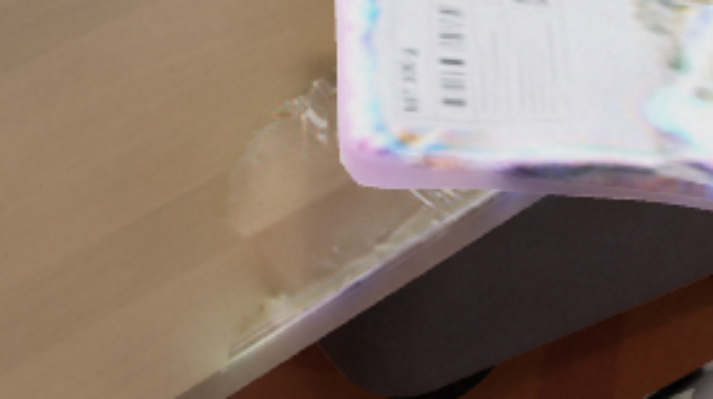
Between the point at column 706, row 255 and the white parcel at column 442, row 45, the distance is 1.00 meters.
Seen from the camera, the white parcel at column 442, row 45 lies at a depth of 1.39 meters.
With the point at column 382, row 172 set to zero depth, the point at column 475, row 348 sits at 0.90 meters.
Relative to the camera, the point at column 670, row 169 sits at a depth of 1.35 meters.
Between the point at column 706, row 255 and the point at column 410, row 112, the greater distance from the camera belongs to the point at column 706, row 255.
